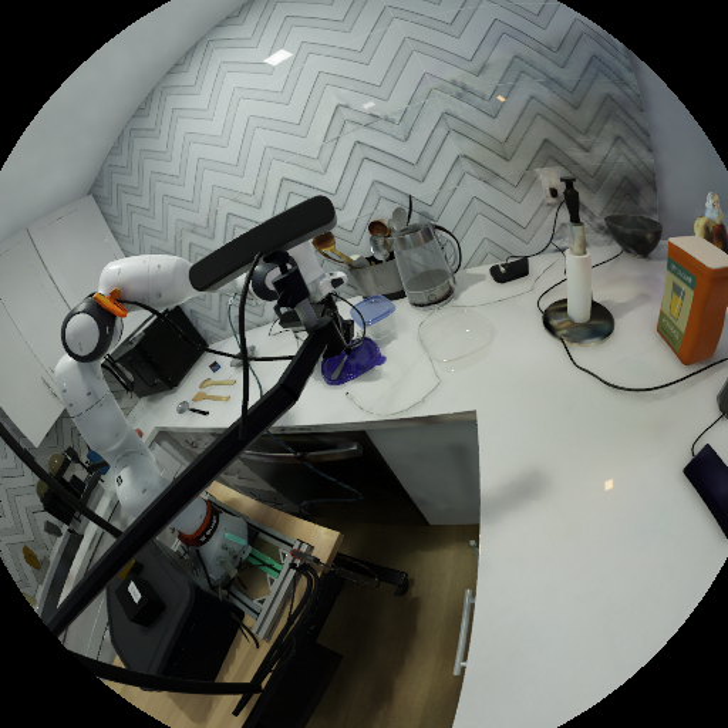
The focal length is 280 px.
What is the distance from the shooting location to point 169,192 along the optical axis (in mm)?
915

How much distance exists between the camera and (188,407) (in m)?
1.002

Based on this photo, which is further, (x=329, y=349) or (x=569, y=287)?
(x=569, y=287)

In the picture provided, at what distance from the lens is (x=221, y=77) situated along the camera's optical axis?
1.825 ft

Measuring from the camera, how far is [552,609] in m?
0.198

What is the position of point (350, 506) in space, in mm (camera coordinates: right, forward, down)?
(-54, 1042, 574)

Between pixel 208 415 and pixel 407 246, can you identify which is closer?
pixel 407 246

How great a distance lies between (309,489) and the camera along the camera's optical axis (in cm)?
100.4

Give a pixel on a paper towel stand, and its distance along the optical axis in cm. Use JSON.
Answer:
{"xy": [575, 332], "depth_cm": 49.6}

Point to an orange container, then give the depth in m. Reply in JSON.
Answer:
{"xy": [680, 333], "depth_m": 0.300}

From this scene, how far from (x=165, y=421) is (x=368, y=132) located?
1367 mm

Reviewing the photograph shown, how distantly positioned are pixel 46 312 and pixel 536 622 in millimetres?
1940

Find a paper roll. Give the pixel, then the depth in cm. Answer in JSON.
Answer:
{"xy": [576, 272], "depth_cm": 44.0}

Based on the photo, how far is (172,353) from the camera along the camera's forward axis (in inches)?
48.59

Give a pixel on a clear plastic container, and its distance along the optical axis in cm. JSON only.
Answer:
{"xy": [451, 349], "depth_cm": 64.9}

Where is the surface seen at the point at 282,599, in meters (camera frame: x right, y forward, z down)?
(-0.185, 0.468, 0.532)

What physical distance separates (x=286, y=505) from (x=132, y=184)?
1860mm

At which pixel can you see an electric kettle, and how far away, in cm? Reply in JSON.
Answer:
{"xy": [421, 248], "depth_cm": 71.5}

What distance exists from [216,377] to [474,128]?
4.391 ft

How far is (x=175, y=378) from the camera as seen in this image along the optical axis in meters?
1.228

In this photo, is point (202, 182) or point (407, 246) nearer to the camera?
point (407, 246)

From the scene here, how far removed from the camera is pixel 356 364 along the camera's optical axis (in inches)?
29.57
